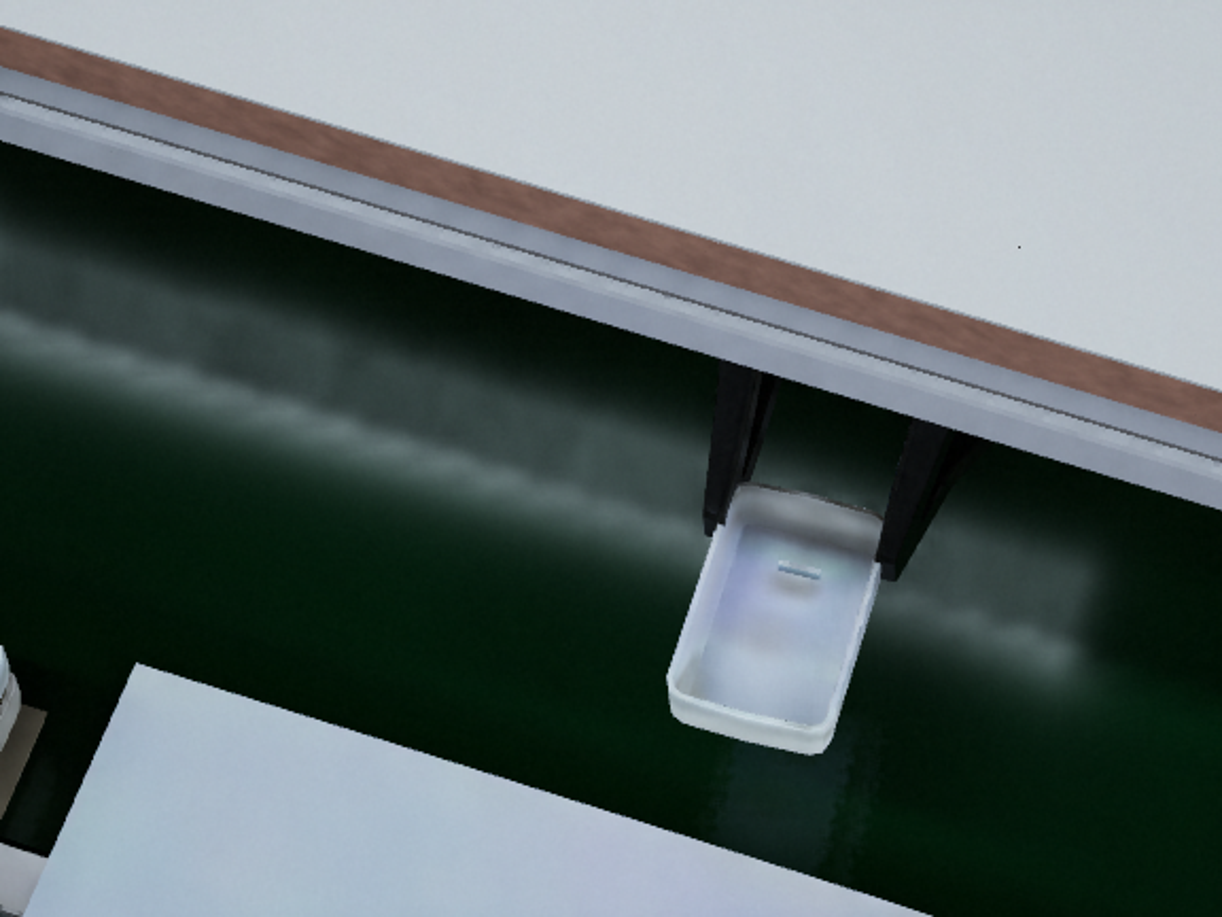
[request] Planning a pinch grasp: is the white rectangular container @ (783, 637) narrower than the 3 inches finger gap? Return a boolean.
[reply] True
